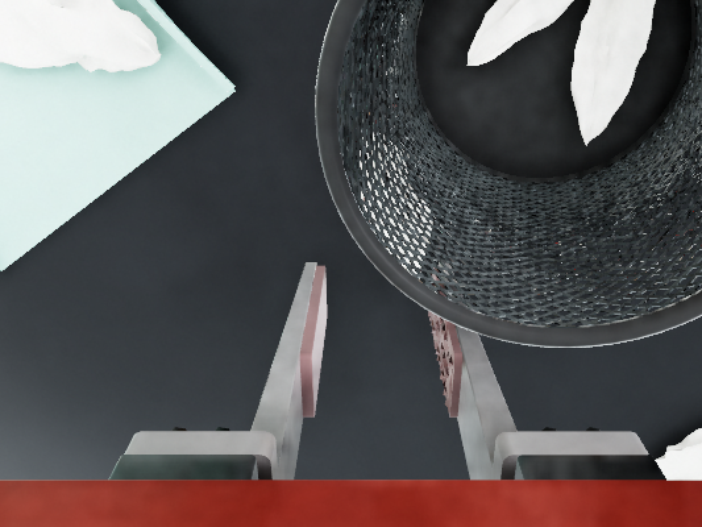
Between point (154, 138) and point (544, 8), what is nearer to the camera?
point (544, 8)

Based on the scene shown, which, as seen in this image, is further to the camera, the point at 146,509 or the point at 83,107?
the point at 83,107

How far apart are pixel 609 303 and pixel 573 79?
8.1 centimetres

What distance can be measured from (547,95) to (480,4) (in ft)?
0.114

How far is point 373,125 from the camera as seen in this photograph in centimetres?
14.7

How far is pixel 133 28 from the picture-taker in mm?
203

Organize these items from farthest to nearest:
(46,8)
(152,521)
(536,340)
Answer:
(46,8), (536,340), (152,521)

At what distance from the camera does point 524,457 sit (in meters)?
0.102

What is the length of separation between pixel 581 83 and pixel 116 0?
0.509ft

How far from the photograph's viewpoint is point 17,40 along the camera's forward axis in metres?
0.210

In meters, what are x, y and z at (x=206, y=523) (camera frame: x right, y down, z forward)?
(-0.021, 0.038, 0.088)

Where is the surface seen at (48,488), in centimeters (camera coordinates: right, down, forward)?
(-4.7, 3.5, 9.5)

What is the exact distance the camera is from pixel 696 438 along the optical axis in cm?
22.8

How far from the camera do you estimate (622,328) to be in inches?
4.71

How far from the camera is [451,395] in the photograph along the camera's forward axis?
15.4cm

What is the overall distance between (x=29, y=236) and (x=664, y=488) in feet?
0.856

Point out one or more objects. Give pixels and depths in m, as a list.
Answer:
- black mesh waste bin (509, 131): 0.196 m

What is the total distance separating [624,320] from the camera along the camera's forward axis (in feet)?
0.396
